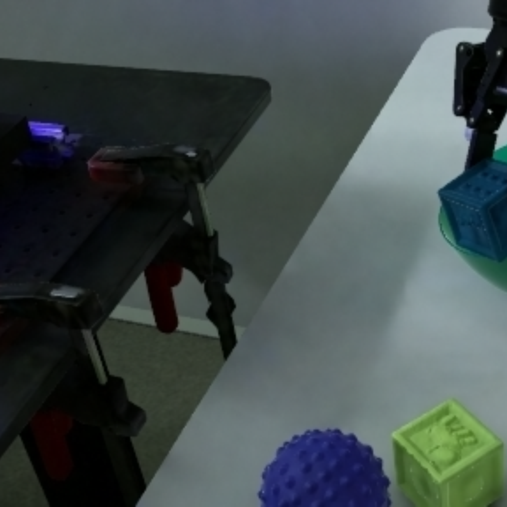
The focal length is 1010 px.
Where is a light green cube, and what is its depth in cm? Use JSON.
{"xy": [439, 460], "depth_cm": 66.2}
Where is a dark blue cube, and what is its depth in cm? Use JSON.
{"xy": [493, 236], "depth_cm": 76.3}
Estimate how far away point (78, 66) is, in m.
1.049
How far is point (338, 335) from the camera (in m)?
0.845
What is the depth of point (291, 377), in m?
0.809
